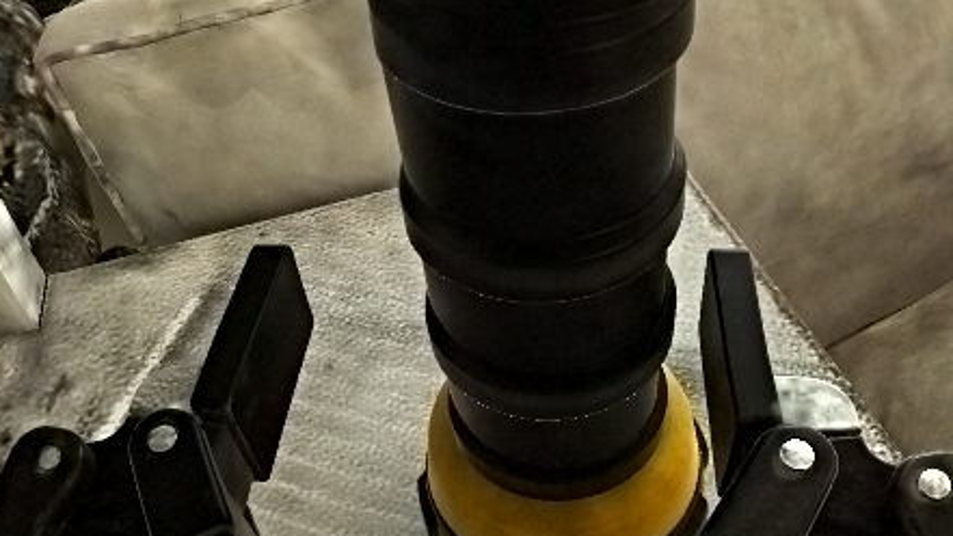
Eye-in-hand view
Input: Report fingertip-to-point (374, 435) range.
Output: 113 mm
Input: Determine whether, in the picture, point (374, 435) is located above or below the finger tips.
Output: below
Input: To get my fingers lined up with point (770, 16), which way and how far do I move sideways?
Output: 105 mm to the right
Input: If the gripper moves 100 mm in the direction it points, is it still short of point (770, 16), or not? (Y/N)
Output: Y
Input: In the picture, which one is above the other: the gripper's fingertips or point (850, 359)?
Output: the gripper's fingertips
